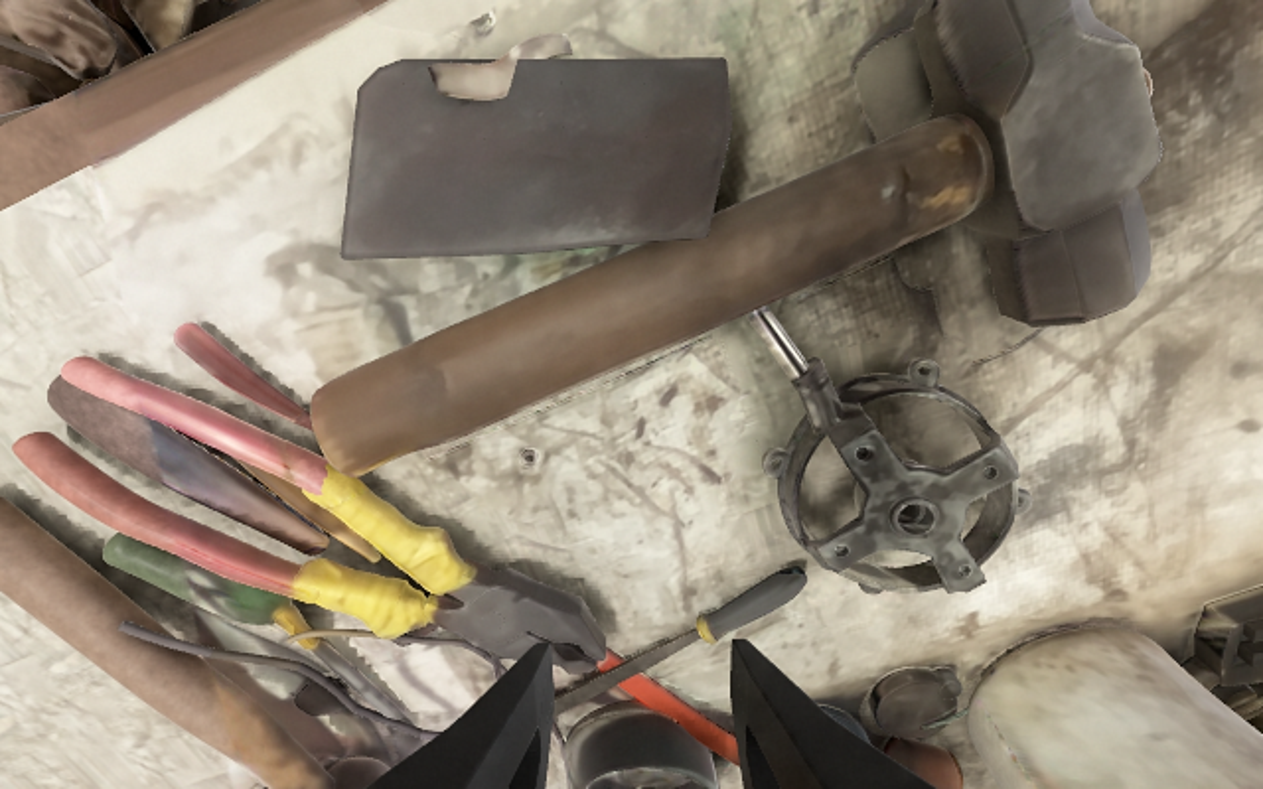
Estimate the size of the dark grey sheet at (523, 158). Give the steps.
Real span ≈ 12.2 cm
Edges: (349, 160), (725, 157)
Span in the image = √((725 − 349)² + (160 − 157)²) = 376 px
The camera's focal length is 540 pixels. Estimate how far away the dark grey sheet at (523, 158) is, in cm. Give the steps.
Depth = focal length × real span ÷ span in the image = 540 × 12.2 ÷ 376 = 17.5 cm
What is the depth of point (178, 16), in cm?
44.5
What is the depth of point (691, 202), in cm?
16.4
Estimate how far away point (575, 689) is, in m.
0.275
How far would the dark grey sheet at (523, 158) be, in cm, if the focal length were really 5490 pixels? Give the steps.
Depth = focal length × real span ÷ span in the image = 5490 × 12.2 ÷ 376 = 178.1 cm
